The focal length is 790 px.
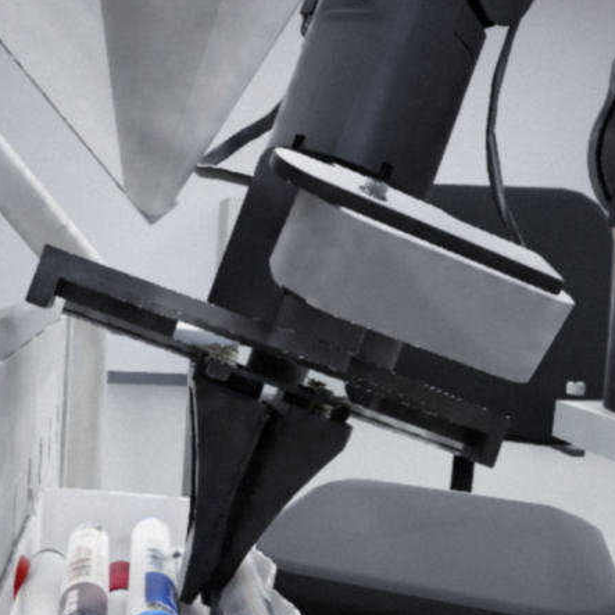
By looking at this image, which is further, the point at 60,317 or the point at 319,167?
the point at 60,317

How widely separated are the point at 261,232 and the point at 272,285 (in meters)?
0.016

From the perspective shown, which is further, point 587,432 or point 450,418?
point 587,432

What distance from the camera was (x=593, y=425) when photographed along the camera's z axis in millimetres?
343

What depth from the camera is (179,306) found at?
0.231 metres

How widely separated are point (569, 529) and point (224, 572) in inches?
36.04

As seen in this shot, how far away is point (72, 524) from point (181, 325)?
31.22 inches

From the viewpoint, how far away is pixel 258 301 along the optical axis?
0.225 m

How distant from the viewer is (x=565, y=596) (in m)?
0.815

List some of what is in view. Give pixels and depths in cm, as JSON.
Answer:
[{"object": "office chair", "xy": [565, 572], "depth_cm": 88.5}, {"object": "marker", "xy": [88, 560], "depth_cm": 25.4}]

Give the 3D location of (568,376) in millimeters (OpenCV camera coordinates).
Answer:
(396, 106, 1197)

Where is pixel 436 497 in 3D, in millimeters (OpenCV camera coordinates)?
(192, 282, 1158)

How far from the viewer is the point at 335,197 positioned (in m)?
0.170

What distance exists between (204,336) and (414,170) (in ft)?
2.801

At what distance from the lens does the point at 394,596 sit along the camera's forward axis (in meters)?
0.808

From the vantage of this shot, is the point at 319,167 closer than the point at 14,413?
Yes

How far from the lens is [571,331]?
3.920 feet

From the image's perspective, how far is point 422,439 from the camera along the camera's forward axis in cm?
26.7
